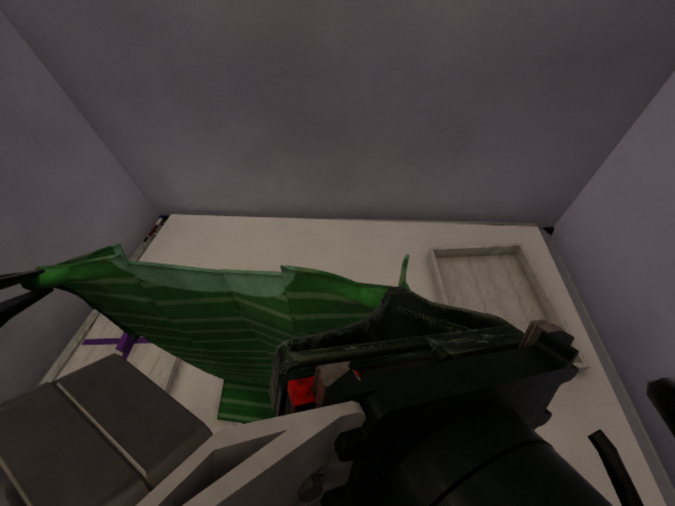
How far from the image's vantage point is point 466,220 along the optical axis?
0.812 meters

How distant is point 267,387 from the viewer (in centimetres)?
52.4

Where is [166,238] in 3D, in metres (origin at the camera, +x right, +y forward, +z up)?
(-0.521, 0.845, 0.043)

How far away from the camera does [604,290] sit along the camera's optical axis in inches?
23.82

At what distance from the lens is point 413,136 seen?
0.633 metres

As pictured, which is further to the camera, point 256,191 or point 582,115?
point 256,191

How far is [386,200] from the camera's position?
790 mm

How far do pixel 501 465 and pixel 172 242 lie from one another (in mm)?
937

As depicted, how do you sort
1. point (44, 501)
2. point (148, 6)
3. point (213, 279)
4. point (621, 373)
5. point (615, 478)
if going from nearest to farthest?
point (44, 501), point (615, 478), point (213, 279), point (148, 6), point (621, 373)

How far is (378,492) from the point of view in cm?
7.1

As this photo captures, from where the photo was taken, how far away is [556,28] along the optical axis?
0.461 meters

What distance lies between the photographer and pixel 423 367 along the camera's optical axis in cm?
7.4

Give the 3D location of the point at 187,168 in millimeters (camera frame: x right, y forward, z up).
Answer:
(-425, 785, 240)

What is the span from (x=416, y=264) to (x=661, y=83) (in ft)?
1.806

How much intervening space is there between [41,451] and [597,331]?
84.2 centimetres

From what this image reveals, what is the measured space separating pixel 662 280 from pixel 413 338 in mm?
670

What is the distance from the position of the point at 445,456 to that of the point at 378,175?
0.712 meters

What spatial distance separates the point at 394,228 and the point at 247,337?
571mm

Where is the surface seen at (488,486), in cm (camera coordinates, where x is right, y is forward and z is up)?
(3.2, 5.9, -5.0)

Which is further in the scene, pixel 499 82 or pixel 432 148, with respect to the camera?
pixel 432 148

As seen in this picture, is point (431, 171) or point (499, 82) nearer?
point (499, 82)

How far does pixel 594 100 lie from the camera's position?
535 mm

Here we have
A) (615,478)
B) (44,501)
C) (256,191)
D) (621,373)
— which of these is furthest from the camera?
(256,191)
